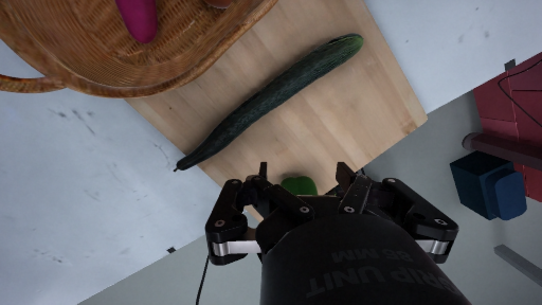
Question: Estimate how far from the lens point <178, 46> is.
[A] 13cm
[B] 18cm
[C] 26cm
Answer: C

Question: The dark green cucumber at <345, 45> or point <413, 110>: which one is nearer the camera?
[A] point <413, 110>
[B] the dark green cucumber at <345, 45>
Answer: B

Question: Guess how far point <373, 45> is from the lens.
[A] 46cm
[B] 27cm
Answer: B

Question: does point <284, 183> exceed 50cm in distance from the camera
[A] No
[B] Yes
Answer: A

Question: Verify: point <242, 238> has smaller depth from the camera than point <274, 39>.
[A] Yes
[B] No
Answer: A

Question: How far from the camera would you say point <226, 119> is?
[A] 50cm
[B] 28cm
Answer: B

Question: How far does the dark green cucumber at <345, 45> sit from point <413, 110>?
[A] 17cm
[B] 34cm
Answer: A

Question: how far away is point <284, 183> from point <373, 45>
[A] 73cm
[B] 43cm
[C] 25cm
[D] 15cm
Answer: C

